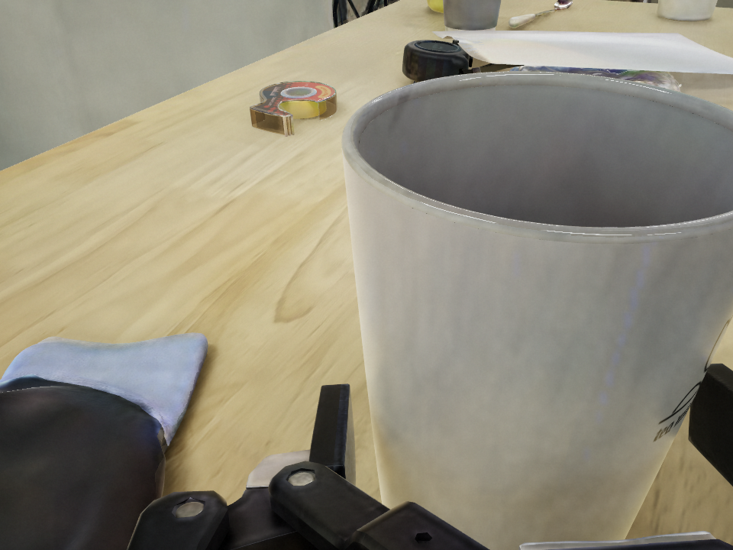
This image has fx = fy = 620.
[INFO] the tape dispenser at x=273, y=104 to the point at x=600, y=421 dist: 42.8 cm
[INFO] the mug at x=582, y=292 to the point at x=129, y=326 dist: 23.5 cm
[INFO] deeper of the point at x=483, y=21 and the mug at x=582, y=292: the point at x=483, y=21
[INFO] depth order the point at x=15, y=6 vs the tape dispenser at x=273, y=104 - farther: the point at x=15, y=6
